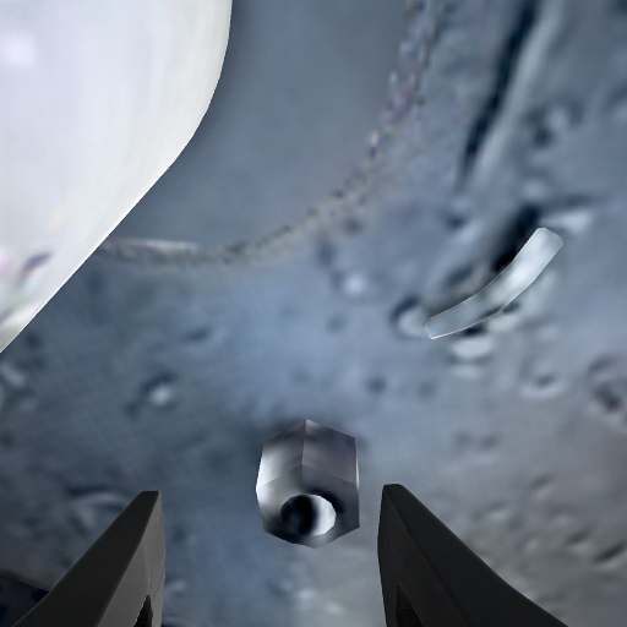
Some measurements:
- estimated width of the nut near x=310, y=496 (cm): 1.5
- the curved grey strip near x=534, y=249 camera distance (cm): 9.2
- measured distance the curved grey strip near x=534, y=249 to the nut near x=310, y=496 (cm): 5.2
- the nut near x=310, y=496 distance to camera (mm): 112
